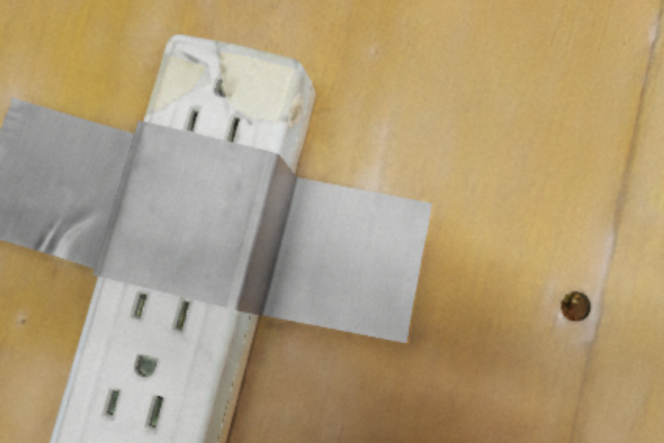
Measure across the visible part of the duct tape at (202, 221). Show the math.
True span: about 4.7 cm
Opposite edges: (184, 297), (221, 139)
Span in the image = sqrt((221 - 184)^2 + (297 - 139)^2) = 162 px
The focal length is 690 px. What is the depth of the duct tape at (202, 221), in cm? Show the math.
Distance = focal length * true span / span in the image = 690 * 4.7 / 162 = 20.0 cm
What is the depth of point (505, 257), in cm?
22.8
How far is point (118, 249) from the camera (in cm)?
20.0
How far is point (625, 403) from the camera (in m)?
0.220
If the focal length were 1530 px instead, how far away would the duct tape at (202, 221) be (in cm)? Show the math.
Distance = focal length * true span / span in the image = 1530 * 4.7 / 162 = 44.4 cm
